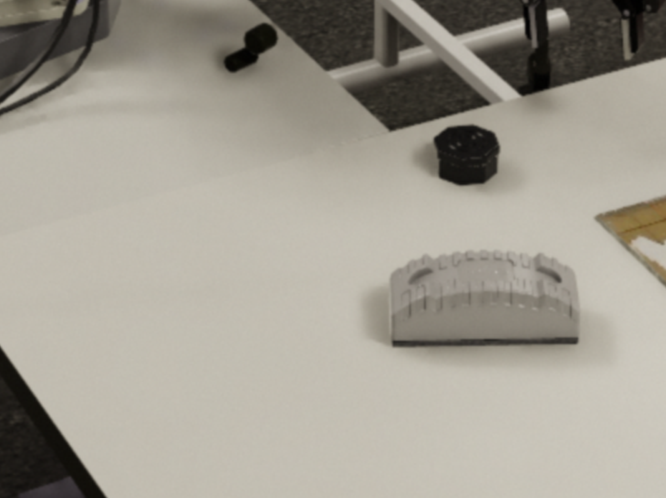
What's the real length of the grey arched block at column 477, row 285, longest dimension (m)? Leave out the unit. 0.14
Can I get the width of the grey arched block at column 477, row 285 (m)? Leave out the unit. 0.07
